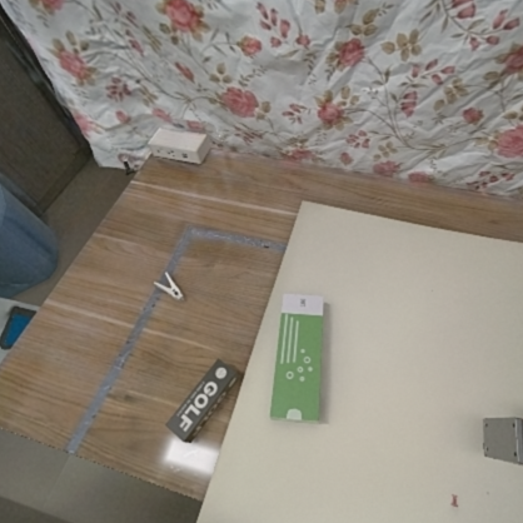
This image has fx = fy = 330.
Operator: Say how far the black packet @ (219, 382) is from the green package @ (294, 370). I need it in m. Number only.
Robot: 0.129
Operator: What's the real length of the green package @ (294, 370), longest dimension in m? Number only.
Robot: 0.206
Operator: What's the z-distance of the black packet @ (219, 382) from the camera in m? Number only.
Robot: 0.559
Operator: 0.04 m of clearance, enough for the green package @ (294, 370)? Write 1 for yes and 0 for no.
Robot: 0
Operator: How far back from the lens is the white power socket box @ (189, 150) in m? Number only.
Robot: 0.856
